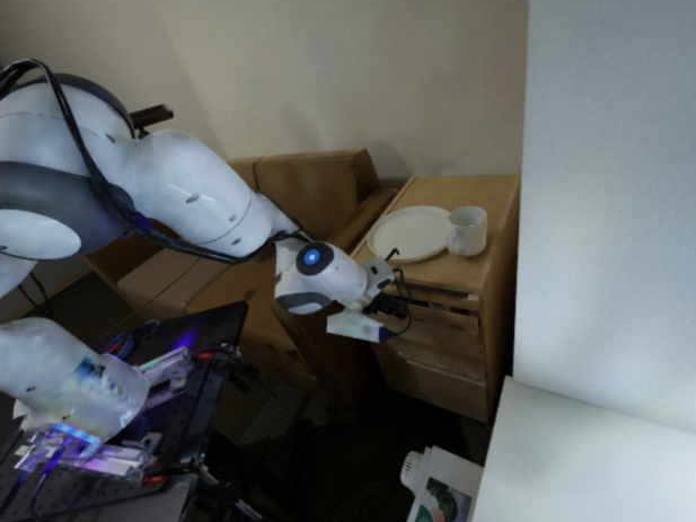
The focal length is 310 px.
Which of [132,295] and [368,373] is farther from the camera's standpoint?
[132,295]

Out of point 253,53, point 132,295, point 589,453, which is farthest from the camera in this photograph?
point 132,295

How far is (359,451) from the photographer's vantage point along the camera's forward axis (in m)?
1.201

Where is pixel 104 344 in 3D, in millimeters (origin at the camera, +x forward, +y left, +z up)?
(953, 690, -241)

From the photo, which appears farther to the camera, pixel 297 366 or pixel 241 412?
pixel 241 412

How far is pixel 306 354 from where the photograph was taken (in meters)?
1.046

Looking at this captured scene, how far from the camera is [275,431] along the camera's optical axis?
1.384 meters

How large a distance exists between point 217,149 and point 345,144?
993mm

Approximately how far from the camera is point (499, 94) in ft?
3.431

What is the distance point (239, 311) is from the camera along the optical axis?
87.9 cm

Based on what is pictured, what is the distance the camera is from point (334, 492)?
3.683 ft

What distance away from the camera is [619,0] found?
17.7 cm

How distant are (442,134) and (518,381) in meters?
1.045

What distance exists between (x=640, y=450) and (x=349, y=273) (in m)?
0.467

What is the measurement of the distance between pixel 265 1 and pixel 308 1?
208 mm

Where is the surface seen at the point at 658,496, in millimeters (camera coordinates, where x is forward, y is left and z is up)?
(321, -345, -262)

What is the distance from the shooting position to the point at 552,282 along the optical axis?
321 mm

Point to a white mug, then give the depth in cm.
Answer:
[468,238], 72.6 cm
